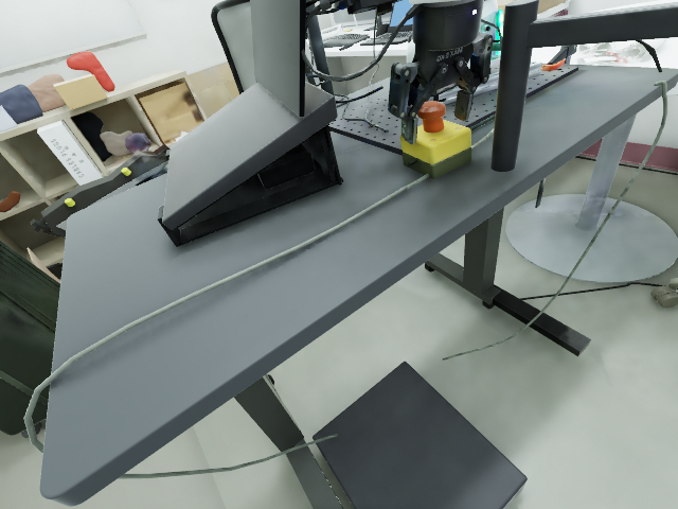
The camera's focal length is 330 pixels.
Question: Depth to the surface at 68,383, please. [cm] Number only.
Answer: 32.7

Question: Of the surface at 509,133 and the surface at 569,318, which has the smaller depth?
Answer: surface at 509,133

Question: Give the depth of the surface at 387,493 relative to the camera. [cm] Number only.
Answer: 78.8

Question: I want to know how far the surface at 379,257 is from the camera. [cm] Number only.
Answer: 37.0

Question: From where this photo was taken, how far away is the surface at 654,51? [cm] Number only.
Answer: 51.3

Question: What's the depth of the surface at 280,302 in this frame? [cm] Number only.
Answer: 34.9

